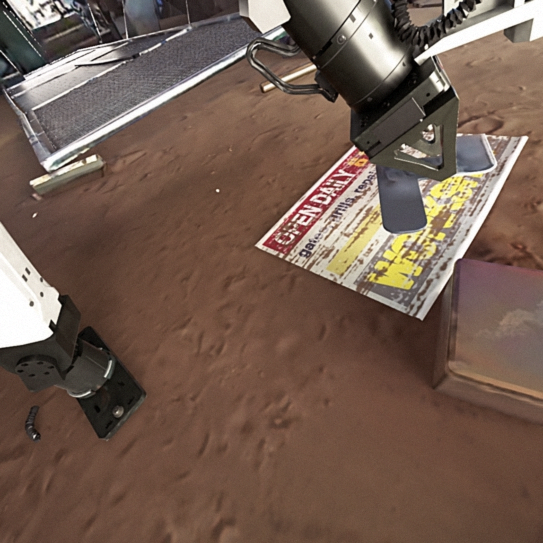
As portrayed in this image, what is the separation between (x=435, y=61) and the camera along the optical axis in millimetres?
183

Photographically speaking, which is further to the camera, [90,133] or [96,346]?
[90,133]

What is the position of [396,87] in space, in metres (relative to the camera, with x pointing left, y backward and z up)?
(-0.090, -0.194, 0.133)

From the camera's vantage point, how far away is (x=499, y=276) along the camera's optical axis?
26.7cm

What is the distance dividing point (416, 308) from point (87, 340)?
506 mm

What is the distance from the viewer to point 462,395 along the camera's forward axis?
0.265 metres

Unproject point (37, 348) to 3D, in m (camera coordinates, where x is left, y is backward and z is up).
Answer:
(0.252, -0.290, -0.083)

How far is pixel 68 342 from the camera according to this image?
317 millimetres

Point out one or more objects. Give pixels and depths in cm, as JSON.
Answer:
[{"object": "plank", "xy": [82, 176], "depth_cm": 92.2}]

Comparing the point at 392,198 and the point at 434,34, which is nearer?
the point at 434,34

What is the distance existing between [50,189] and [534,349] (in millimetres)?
1251

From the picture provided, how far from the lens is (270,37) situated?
3.773 feet

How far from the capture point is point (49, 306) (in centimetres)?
29.4

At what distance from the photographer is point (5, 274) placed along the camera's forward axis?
0.781 feet

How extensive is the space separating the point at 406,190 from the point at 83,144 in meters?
1.060

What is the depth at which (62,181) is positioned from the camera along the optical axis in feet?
3.006

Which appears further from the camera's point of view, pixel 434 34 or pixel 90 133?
pixel 90 133

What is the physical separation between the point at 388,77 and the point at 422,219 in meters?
0.108
